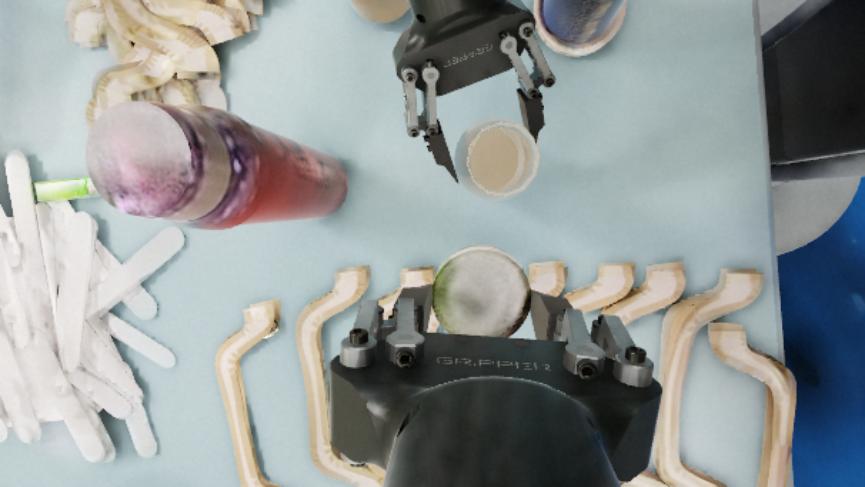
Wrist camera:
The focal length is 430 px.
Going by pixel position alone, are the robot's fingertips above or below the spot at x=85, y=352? Above
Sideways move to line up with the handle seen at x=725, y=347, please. 25.5 cm to the right
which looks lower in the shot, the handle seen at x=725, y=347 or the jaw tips The handle seen at x=725, y=347
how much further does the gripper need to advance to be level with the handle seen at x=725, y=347 Approx. 18.5 cm
